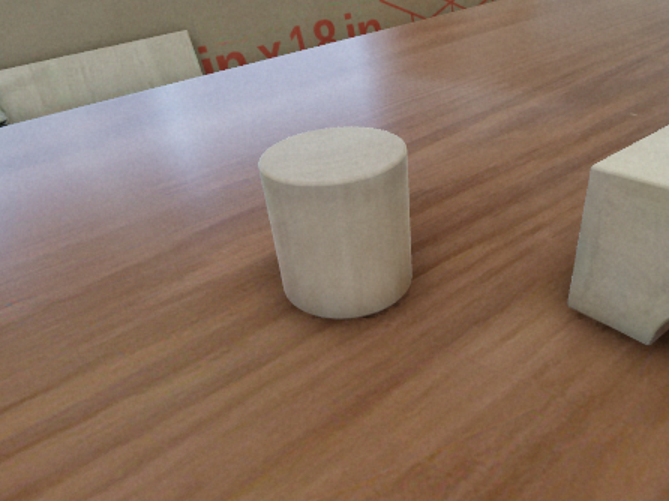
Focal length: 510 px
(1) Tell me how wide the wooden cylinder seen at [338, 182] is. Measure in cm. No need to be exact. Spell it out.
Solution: three centimetres
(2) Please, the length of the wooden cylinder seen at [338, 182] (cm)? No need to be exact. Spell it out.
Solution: four centimetres
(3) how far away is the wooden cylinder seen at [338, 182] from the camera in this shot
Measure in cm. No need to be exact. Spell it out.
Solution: nine centimetres
